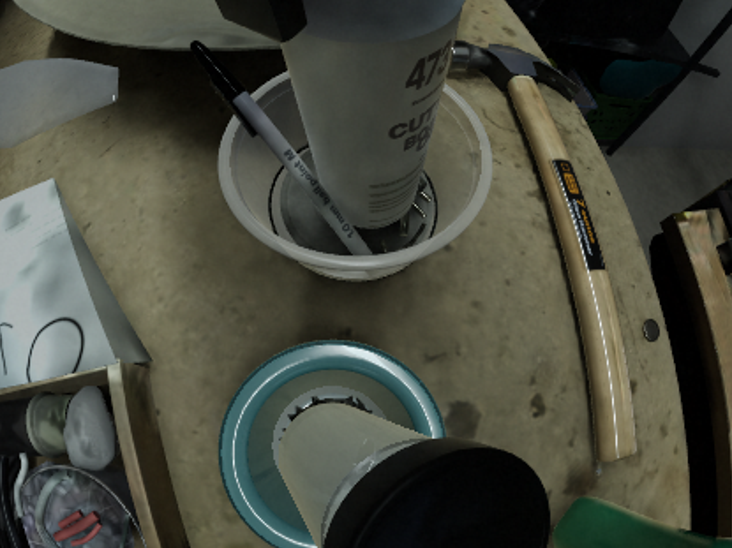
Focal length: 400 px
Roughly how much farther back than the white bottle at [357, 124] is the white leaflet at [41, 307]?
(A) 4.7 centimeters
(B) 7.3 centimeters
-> (A)
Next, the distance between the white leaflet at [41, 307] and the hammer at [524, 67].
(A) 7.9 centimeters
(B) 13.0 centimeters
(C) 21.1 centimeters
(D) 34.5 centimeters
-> (D)
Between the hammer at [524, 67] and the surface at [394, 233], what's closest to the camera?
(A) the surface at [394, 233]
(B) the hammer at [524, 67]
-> (A)
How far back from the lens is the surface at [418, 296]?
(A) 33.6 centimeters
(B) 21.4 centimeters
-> (B)
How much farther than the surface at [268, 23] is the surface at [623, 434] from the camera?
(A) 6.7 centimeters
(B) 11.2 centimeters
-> (B)
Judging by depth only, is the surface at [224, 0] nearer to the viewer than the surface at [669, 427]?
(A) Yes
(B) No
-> (A)
